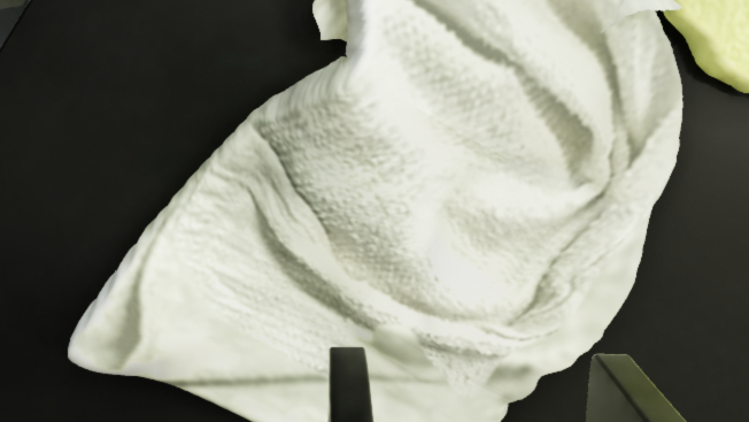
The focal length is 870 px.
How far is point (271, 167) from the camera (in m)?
0.353
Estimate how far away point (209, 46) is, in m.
0.369
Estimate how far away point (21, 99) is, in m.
0.375
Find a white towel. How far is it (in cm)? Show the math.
Position in the image: (546, 91)
Edges: (270, 97), (607, 326)
Size in pixels = sqrt((607 - 270)^2 + (326 - 97)^2) = 407 px
Physical size: about 16.6 cm
Depth = focal length * physical size / size in pixels = 870 * 16.6 / 407 = 35.5 cm
